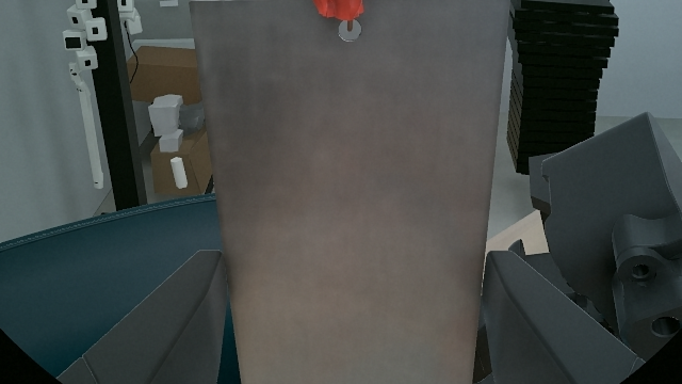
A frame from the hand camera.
closest to lens, the point at 111,169 or the point at 293,84: The point at 293,84.
camera range to the point at 288,258: 12.2 centimeters.
the point at 169,153 observed depth: 198.8 centimeters.
deeper object, the point at 115,186 vs the point at 333,212: The point at 115,186.
the point at 423,72 z distance from camera: 10.4 centimeters.
dist the point at 111,169 to the point at 423,72: 169.4 centimeters.
direct distance the point at 288,258–the point at 169,153: 192.6 centimeters.
